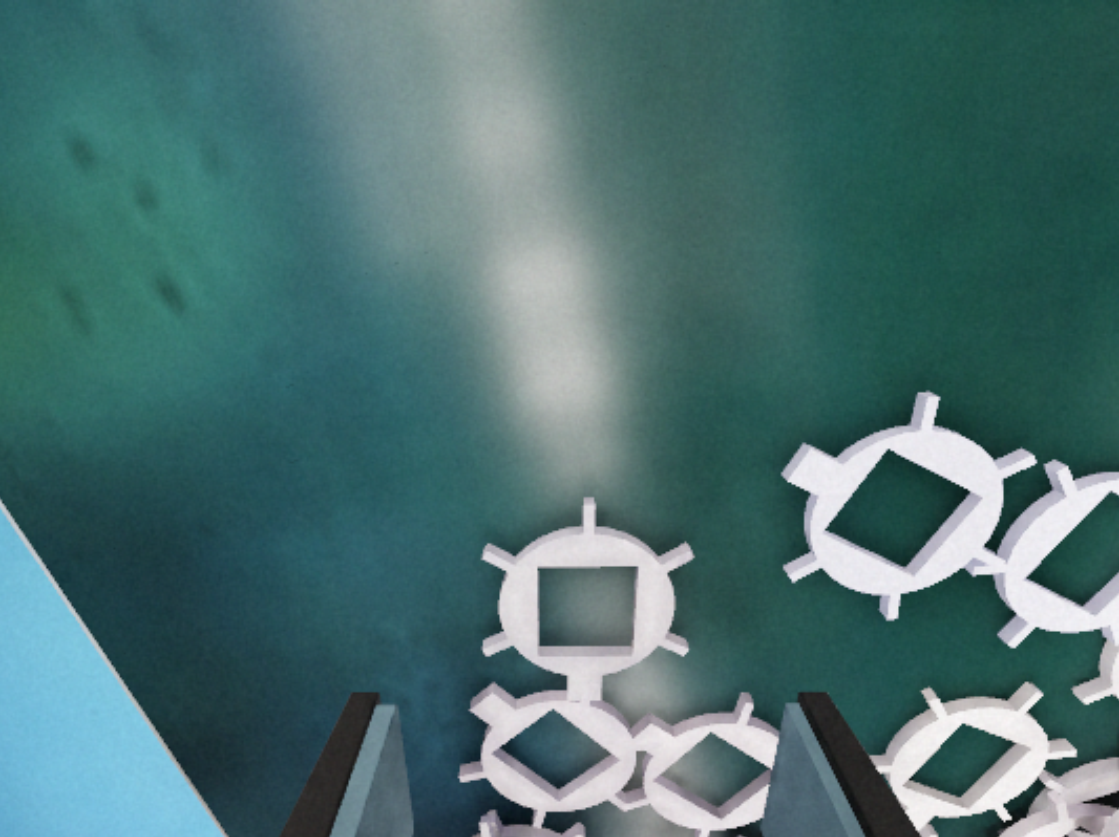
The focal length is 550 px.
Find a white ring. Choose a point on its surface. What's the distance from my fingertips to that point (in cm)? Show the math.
Where the fingertips would meet: pixel (587, 766), depth ~ 8.8 cm
White ring: pixel (572, 544), depth ~ 11.2 cm
Forward = object depth - fingertip depth = 11.2 - 8.8 = 2.4 cm
Right of the fingertips ~ -0.2 cm
Down from the fingertips ~ -3.0 cm
Straight-line distance = sqrt(forward**2 + right**2 + down**2) = sqrt(2.4**2 + (-0.2)**2 + (-3.0)**2) = 3.8 cm
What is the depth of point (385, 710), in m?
0.081
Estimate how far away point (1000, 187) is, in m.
0.092
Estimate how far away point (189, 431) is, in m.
0.107
